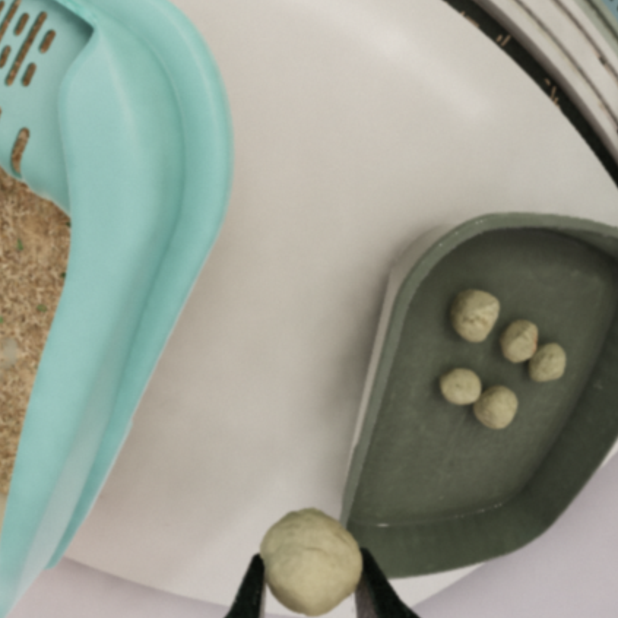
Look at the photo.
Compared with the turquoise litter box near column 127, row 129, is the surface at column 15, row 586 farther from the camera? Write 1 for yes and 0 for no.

1

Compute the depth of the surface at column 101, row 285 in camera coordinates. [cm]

10.0 centimeters, roughly.

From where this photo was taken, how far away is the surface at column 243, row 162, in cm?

Maybe 19.9 centimeters.

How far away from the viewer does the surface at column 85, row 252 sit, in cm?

Looks like 9.6 centimeters.

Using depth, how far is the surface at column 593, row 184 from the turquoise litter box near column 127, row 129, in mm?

About 295 millimeters, straight-line.

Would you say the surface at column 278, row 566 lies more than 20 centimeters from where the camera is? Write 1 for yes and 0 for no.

0

